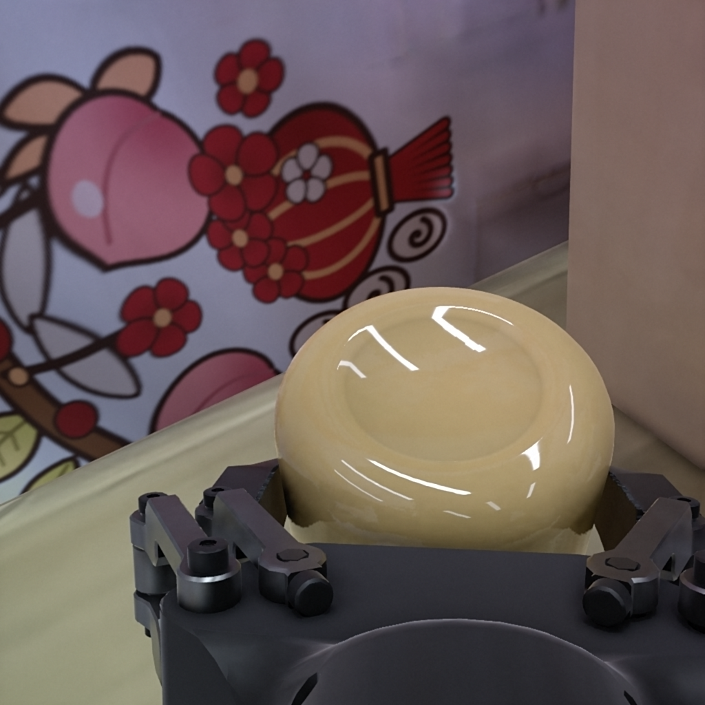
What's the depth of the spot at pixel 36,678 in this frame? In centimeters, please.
The depth is 34.3 centimetres.
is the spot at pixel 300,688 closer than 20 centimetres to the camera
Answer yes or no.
yes
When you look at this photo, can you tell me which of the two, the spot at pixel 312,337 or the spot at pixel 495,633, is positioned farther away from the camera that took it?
I'd go with the spot at pixel 312,337.
